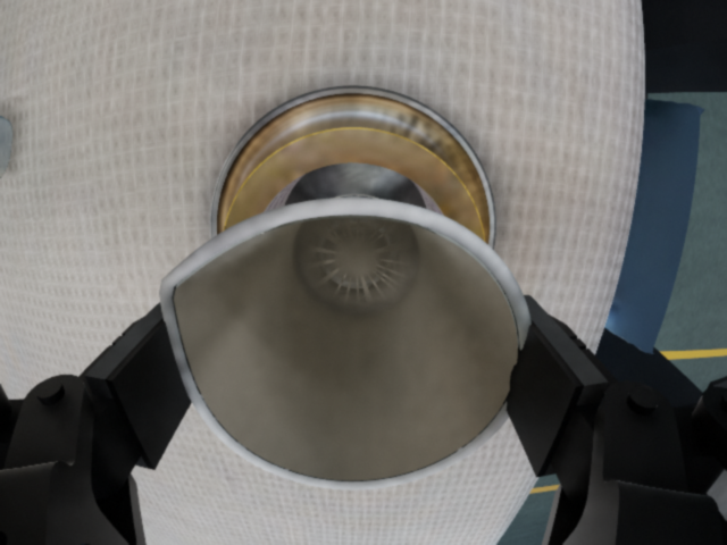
How far away from the viewer does the white cup at <387, 376> sit? In cm, please.
=> ~11.4 centimeters.
What is the true 3D distance from the spot at pixel <542, 35> to the spot at pixel <145, 16>? In cm, please.
=> ~20.9 centimeters.
Give me the range from the camera to the spot at pixel <3, 236>. In cm, please.
=> ~17.3 centimeters.
distance from camera to the spot at pixel <145, 16>? In cm, please.
=> ~13.2 centimeters.
Check if the spot at pixel <537, 288> is closer to camera than the spot at pixel <411, 18>.
=> No.
